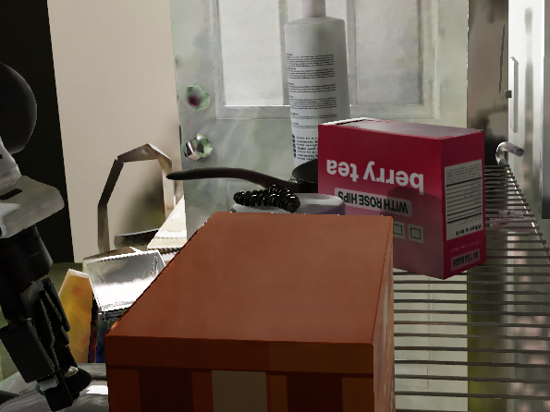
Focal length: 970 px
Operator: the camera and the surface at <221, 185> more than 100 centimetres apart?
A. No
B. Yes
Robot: B
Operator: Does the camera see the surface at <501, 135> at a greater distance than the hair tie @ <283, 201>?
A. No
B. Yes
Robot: B
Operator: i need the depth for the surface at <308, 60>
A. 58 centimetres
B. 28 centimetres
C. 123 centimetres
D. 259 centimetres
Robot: C
